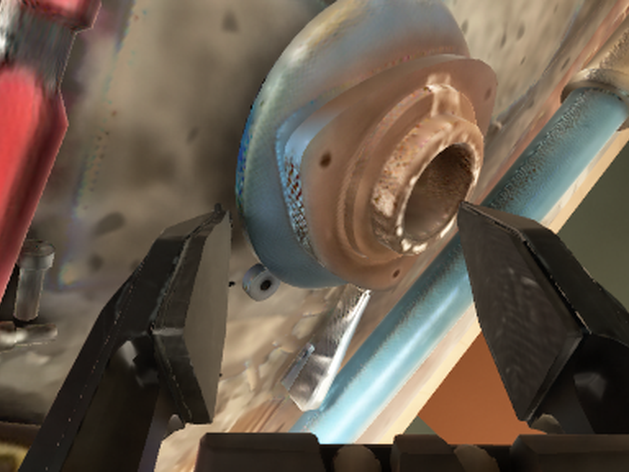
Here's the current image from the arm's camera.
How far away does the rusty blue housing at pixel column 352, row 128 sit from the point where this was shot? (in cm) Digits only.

10.0

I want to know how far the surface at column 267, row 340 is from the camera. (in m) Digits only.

0.176

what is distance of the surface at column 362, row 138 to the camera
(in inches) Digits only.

4.1

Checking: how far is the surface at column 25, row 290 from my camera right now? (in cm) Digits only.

9.1

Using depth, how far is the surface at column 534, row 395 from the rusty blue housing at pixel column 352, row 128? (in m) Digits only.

0.068

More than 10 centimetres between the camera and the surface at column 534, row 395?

No.

